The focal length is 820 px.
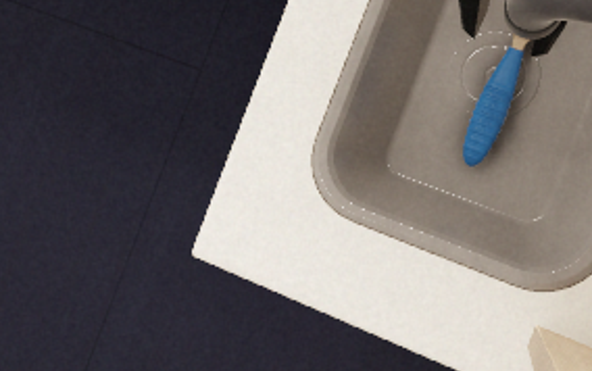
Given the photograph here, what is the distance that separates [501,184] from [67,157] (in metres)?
0.76

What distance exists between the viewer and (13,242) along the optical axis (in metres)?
1.18

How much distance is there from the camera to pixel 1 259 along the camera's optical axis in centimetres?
118.2

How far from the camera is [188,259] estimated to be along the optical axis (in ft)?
3.65

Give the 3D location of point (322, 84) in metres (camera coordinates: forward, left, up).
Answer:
(0.547, -0.017, 0.068)

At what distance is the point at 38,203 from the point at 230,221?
0.70 metres

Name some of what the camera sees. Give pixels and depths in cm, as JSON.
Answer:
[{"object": "blue fork", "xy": [492, 105], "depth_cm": 55.6}]

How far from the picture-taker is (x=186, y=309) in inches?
43.62

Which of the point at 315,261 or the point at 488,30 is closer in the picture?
the point at 315,261

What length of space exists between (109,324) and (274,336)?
0.777 ft

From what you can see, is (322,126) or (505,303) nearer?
(505,303)

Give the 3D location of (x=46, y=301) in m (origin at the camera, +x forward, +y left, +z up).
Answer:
(1.159, 0.353, -0.164)

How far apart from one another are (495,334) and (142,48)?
0.78 meters

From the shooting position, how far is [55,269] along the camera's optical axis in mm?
1160

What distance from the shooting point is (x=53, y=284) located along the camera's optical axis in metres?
1.16

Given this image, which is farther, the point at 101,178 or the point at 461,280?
the point at 101,178

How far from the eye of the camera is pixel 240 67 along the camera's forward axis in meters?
1.11

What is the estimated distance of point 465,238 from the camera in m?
0.52
